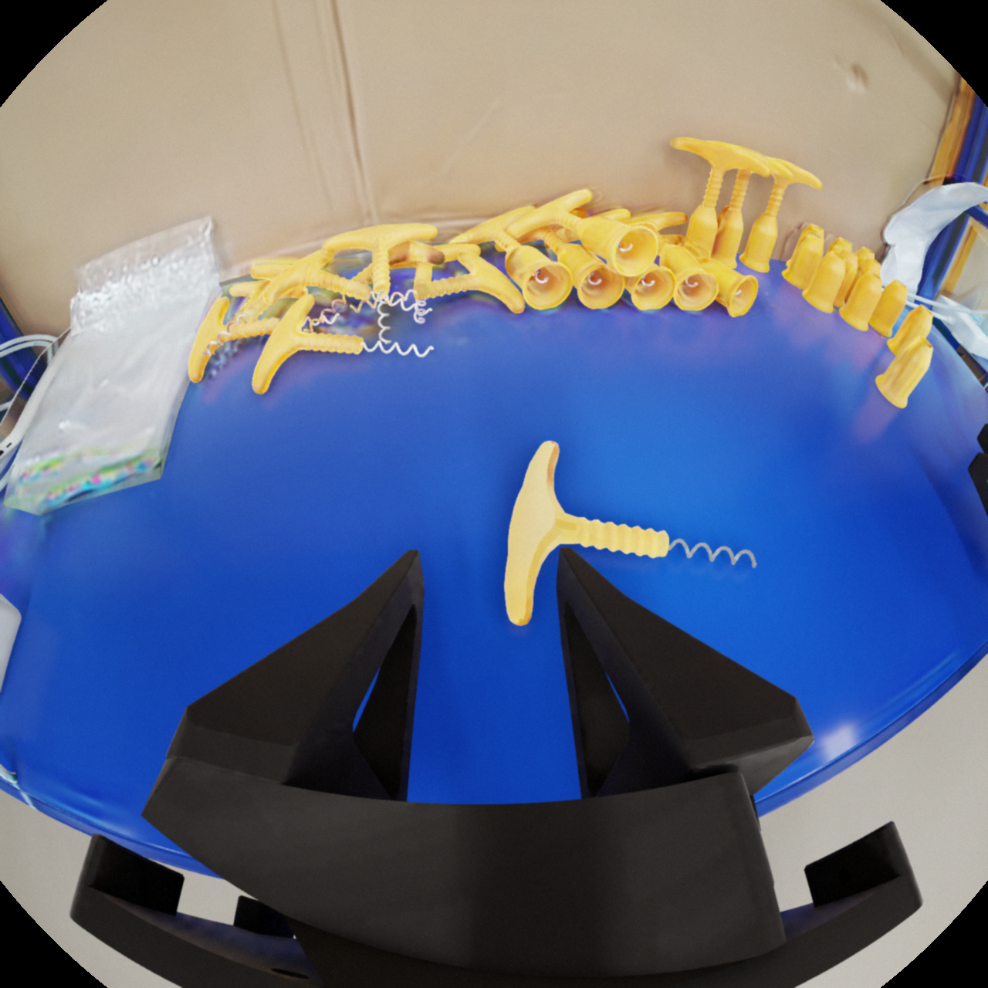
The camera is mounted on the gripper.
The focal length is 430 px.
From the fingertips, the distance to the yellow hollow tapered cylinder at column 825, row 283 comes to 38.7 cm.
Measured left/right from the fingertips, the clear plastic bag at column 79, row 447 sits 27.6 cm to the left.
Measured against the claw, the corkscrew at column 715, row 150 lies right.
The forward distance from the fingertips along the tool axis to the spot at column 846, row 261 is 24.2 cm.
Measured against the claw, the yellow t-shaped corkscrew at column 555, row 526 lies right.
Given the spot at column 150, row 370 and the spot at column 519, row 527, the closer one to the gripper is the spot at column 519, row 527.
